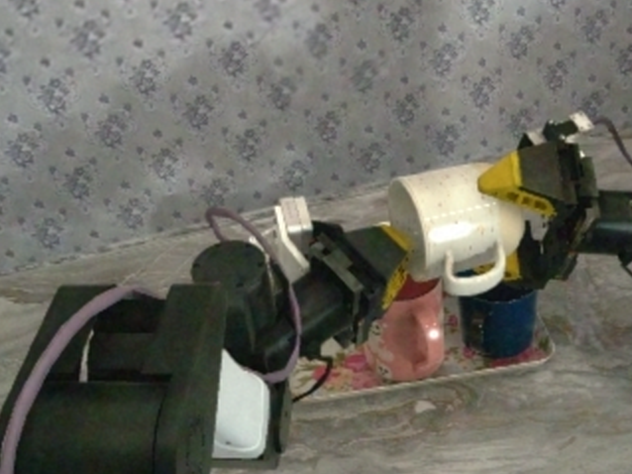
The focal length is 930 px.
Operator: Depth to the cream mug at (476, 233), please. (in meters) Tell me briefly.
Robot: I'd say 0.75 meters.
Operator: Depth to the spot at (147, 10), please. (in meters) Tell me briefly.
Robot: I'd say 1.13 meters.
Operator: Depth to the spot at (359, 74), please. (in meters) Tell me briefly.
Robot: I'd say 1.25 meters.
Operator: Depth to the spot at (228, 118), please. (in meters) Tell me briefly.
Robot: I'd say 1.24 meters.
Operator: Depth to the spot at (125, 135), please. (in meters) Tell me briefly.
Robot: I'd say 1.21 meters.
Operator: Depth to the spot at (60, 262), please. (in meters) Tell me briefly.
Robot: I'd say 1.28 meters.
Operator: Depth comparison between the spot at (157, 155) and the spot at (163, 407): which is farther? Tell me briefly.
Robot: The spot at (157, 155) is deeper.
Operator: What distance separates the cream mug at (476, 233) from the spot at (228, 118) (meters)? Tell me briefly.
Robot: Just about 0.56 meters.
